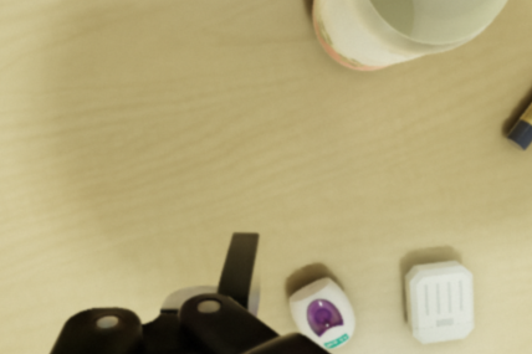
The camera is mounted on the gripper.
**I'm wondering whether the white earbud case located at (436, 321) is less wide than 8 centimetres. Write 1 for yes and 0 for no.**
1

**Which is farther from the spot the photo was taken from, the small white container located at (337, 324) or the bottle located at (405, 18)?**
the small white container

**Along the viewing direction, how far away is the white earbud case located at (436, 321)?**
38.9 centimetres

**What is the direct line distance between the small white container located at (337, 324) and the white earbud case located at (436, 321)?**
6.9 centimetres

